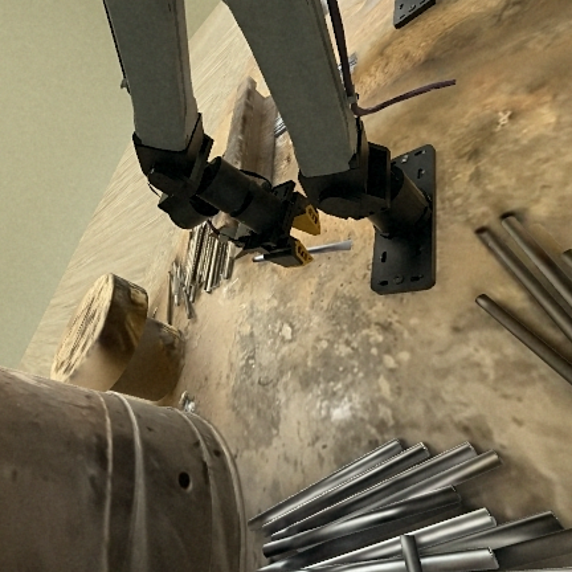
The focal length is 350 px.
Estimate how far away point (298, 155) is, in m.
0.338
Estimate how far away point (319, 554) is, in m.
0.327
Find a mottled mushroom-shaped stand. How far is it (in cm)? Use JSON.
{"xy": [146, 354], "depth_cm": 63.4}
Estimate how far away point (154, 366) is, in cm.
64.1
